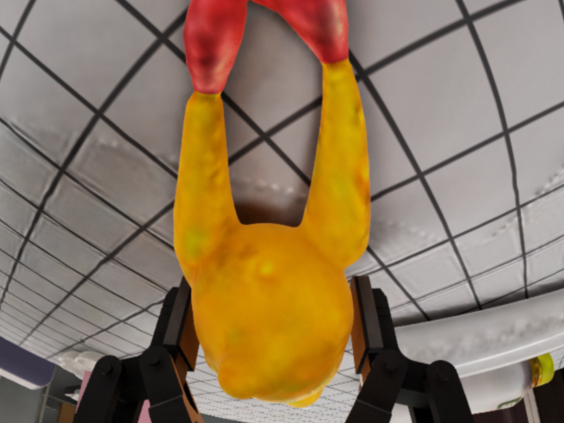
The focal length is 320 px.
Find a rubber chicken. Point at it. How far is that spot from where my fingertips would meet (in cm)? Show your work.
Where the fingertips would meet: pixel (275, 289), depth ≈ 14.0 cm
Rubber chicken: pixel (283, 323), depth ≈ 9.7 cm
Ahead = object depth − fingertip depth = 9.7 − 14.0 = -4.3 cm
Right of the fingertips ≈ 0.5 cm
Down from the fingertips ≈ 0.4 cm
Distance = √(ahead² + right² + down²) = √((-4.3)² + 0.5² + 0.4²) = 4.3 cm
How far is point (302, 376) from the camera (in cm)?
10.2
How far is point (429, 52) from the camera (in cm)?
8.0
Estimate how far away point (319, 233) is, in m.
0.112
